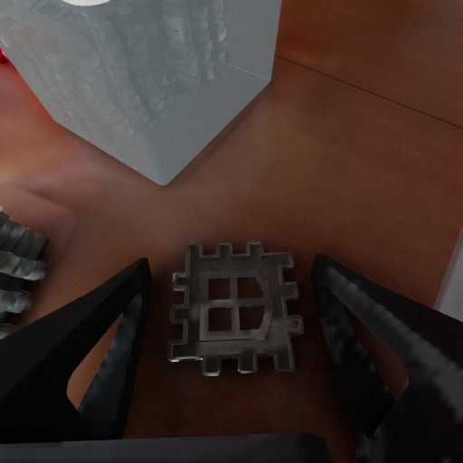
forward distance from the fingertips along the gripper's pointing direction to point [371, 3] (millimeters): 222
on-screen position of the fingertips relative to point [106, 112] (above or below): below
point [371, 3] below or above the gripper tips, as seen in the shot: above
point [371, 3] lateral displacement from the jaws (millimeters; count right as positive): +132
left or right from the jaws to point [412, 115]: right
